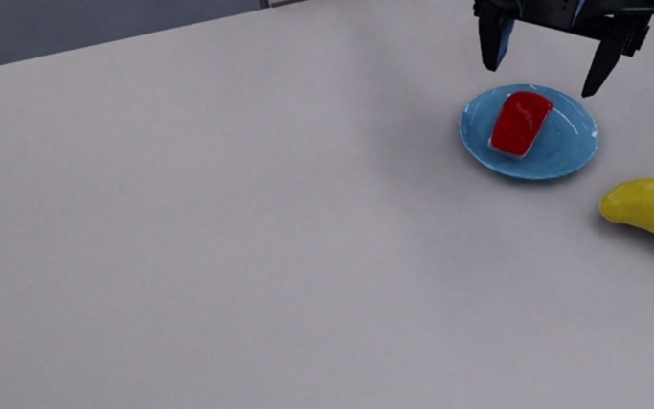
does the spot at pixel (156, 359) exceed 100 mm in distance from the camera Yes.
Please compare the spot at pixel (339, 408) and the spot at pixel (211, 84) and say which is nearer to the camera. That would be the spot at pixel (339, 408).
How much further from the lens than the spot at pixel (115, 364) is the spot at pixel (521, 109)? The gap is 56 mm.
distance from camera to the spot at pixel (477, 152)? Roughly 390 mm.
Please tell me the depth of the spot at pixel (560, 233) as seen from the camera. About 350 mm.
